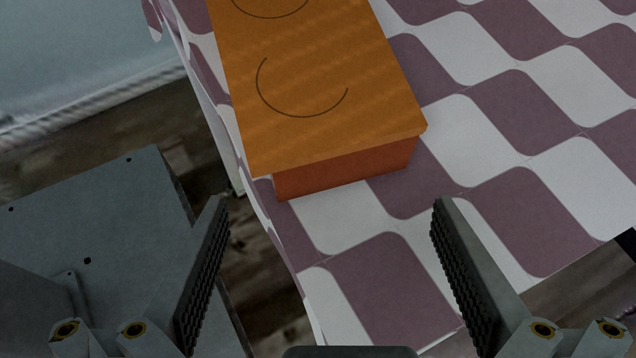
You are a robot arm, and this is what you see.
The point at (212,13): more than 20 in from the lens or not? No
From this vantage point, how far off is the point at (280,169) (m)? 0.31 m
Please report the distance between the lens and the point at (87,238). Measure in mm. 802 mm
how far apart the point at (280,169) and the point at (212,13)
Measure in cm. 16 cm
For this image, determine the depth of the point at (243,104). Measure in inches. 13 in
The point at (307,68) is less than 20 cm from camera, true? No
